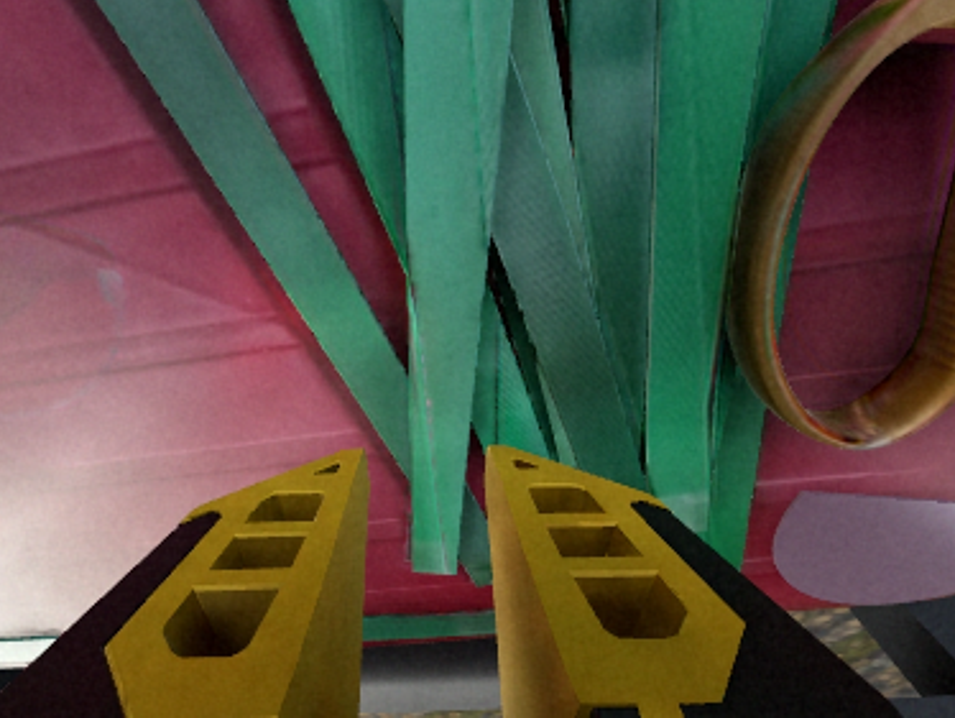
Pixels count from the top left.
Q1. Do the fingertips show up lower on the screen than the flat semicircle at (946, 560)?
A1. No.

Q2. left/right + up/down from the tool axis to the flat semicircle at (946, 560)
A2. Right 7 inches / down 2 inches.

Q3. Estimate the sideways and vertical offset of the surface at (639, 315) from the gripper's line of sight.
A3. Right 2 inches / up 1 inch.

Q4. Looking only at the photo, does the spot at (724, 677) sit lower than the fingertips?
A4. Yes.

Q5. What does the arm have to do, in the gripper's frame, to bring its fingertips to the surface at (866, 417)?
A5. Right 4 inches / up 0 inches / forward 0 inches.

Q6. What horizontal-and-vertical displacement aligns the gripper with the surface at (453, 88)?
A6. Right 0 inches / up 3 inches.

